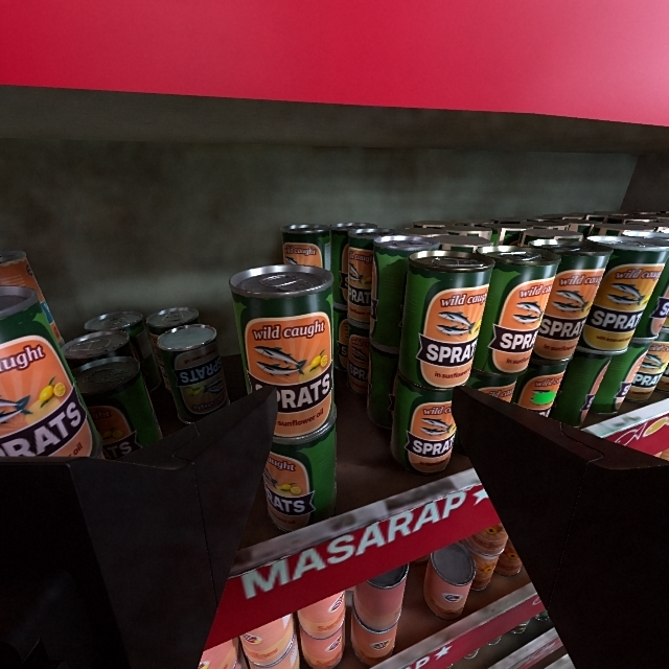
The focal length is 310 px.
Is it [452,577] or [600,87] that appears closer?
[600,87]

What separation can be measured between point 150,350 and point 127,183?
181 millimetres

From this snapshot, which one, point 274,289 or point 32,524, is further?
point 274,289

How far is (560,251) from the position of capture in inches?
8.65

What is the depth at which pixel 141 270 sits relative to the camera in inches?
14.40

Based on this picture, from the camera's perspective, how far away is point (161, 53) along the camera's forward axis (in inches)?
2.97

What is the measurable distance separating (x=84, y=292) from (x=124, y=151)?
16.1 centimetres

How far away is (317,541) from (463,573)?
29.5cm

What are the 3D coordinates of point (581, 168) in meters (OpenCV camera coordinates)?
(0.412, -0.276, 0.519)

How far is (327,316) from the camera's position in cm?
15.9

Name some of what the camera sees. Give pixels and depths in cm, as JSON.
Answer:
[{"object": "green fish can", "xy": [278, 307], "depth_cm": 14.1}]

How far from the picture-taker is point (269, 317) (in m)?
0.14

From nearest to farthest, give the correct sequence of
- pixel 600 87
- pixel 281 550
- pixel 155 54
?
pixel 155 54, pixel 600 87, pixel 281 550

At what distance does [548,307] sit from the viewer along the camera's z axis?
23.7 centimetres

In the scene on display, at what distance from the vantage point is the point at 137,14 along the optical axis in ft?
0.23

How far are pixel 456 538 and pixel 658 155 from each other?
2.330 feet

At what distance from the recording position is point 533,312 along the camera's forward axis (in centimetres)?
21.1

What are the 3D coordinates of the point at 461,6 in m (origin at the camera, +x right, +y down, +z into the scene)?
(0.038, -0.097, 0.092)
